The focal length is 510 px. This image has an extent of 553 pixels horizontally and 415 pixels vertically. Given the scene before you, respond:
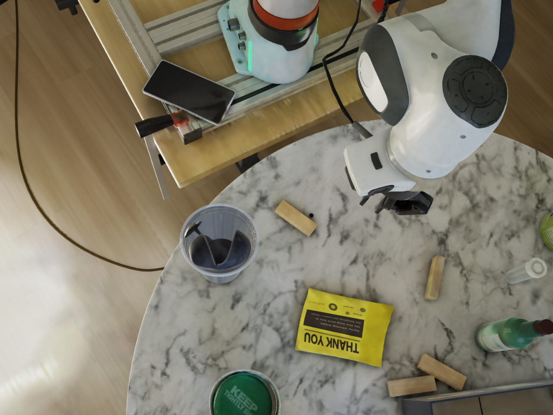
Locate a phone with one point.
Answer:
(167, 79)

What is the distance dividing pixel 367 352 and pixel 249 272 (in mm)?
235

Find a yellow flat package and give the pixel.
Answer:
[330,321]

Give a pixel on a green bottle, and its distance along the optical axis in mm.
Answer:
(519, 337), 758 mm

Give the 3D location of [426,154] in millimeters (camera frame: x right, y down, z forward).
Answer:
(161, -57, 543)

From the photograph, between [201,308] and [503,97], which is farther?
[201,308]

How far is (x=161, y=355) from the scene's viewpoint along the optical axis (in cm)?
80.9

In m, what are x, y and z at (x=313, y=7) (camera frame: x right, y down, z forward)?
(0.062, -0.334, 0.847)

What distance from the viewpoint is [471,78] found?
0.484m

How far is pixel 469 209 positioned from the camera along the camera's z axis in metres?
0.949

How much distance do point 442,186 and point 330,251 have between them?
25.7 cm

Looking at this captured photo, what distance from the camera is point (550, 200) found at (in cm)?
97.1

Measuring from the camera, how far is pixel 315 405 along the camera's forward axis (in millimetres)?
806

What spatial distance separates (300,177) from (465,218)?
1.039ft

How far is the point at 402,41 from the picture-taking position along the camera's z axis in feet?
1.729

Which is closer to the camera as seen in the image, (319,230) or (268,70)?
(319,230)

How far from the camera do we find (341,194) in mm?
933

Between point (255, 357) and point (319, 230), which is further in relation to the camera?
point (319, 230)

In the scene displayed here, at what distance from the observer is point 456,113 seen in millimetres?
480

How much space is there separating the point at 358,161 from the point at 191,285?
1.267ft

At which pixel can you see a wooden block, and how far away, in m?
(305, 222), 0.892 m
